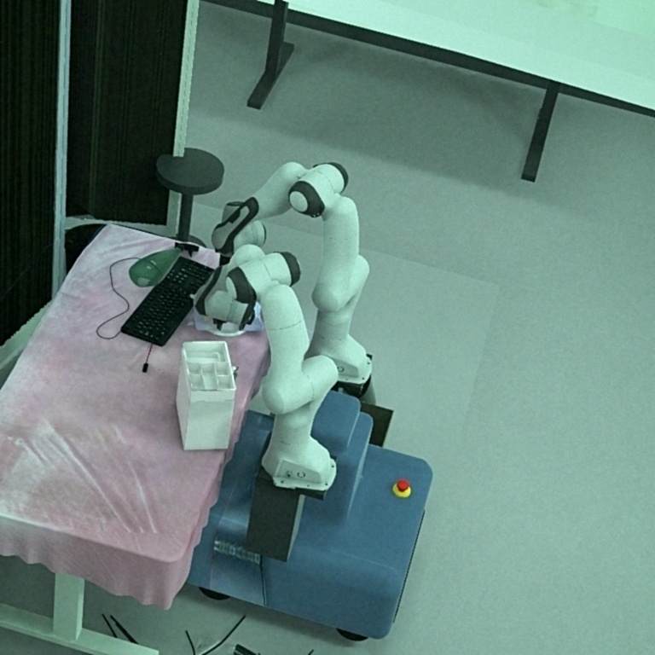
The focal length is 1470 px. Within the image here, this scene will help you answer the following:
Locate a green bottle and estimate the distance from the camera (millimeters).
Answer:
(157, 262), 4973 millimeters

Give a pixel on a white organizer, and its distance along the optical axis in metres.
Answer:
(198,385), 4.358 metres

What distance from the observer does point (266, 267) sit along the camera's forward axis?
4.147 m

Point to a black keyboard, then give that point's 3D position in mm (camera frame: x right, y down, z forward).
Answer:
(159,310), at (-556, -58, 4881)

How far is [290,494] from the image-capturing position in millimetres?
4409

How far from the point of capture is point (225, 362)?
440.2cm

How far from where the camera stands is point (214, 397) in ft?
14.156

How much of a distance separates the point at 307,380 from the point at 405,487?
2.906 feet

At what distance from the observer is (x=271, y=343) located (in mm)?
4148

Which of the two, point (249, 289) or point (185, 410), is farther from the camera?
point (185, 410)

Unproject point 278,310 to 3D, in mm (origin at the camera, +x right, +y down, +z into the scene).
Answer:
(-137, -46, 4095)

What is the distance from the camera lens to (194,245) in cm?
516.7

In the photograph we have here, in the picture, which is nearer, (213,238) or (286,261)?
(286,261)

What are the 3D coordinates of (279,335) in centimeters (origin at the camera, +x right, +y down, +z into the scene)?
(-13.5, 2.3, 411.8)

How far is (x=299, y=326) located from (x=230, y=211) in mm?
768

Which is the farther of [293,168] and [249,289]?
[293,168]

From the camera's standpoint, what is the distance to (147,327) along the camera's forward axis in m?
4.805

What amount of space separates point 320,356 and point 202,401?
14.79 inches

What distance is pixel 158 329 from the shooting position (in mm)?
4809

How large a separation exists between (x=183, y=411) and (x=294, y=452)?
0.373m
